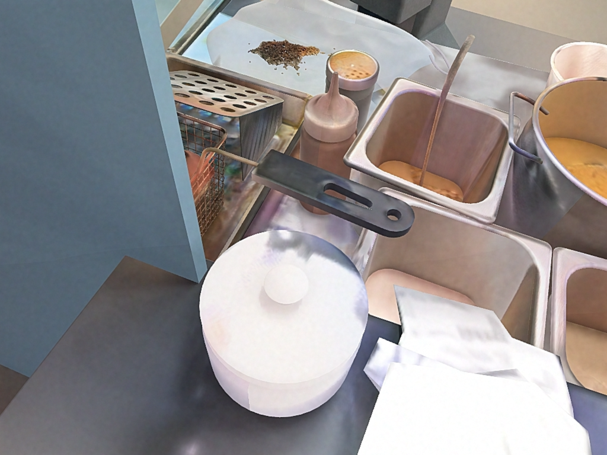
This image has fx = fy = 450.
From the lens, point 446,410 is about 224mm away.
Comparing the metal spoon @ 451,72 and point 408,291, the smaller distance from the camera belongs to point 408,291.
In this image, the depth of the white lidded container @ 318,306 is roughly 228mm.
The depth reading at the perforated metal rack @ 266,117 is 618mm.
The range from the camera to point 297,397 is 228mm.
